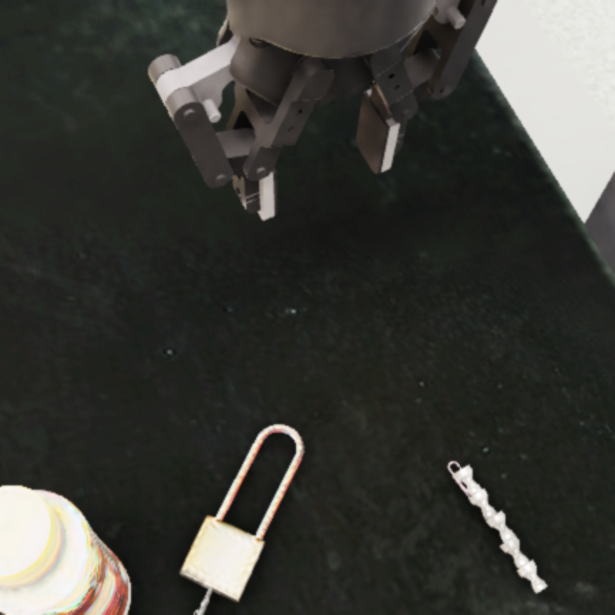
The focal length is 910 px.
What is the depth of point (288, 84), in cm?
34.0
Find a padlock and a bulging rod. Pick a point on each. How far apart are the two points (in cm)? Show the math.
Padlock: at (218, 543), depth ≈ 52.3 cm
Bulging rod: at (523, 565), depth ≈ 52.0 cm
Gap across the image ≈ 17.4 cm
Depth gap = 52.3 − 52.0 = 0.3 cm
Straight-line distance = √(gap across the image² + depth gap²) = √(17.4² + 0.3²) = 17.4 cm
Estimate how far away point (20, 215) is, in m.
0.641
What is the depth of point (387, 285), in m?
0.611
